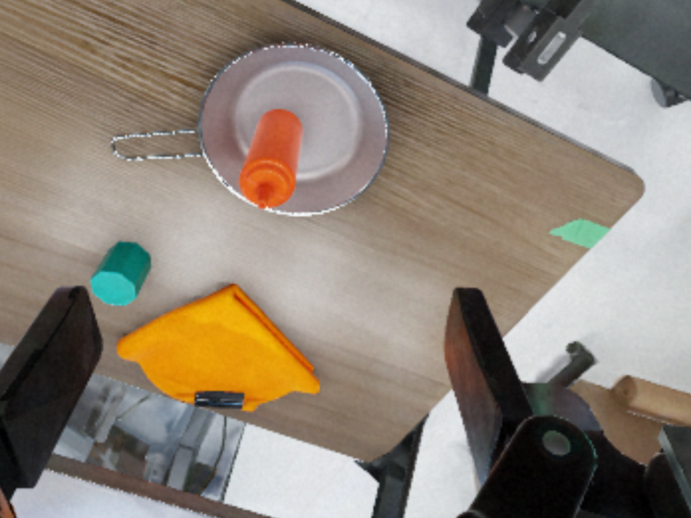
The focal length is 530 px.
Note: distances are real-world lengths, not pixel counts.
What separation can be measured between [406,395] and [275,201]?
34.4 cm

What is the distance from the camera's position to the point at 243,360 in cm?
53.5

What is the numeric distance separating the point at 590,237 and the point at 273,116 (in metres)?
0.28

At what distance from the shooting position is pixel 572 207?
434 mm

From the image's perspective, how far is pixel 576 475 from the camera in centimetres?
8.7

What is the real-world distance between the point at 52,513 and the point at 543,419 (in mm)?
545

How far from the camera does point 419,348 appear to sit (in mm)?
546

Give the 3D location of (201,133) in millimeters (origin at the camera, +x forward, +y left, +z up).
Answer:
(367, 104, 92)

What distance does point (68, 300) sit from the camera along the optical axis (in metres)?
0.12

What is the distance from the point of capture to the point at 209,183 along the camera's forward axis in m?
0.42

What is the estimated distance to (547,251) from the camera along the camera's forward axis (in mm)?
463

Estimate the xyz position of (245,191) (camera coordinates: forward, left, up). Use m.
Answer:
(0.316, 0.062, 0.043)

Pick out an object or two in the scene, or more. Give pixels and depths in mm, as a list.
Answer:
- orange-red sauce bottle (263, 179): 310 mm
- silver pan (352, 143): 396 mm
- green octagonal cylinder (116, 272): 435 mm
- orange folded cloth (211, 330): 508 mm

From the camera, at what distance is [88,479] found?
0.47m

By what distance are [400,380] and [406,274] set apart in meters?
0.14
